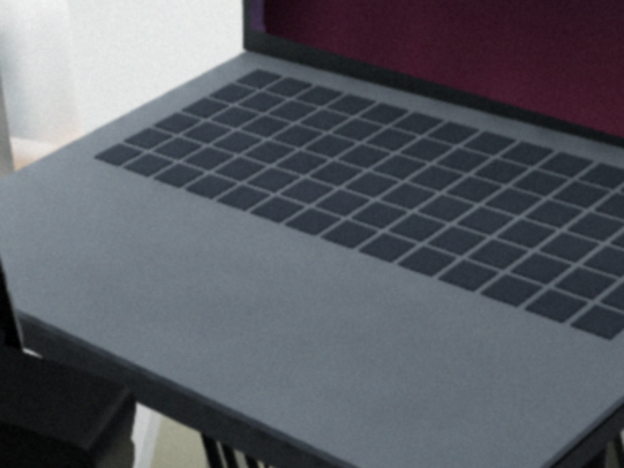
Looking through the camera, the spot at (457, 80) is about 28.4in away.
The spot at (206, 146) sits 28.5in from the camera.
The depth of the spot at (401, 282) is 23.8in.
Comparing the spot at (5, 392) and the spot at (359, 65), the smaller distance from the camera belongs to the spot at (5, 392).
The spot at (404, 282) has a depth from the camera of 23.8in.
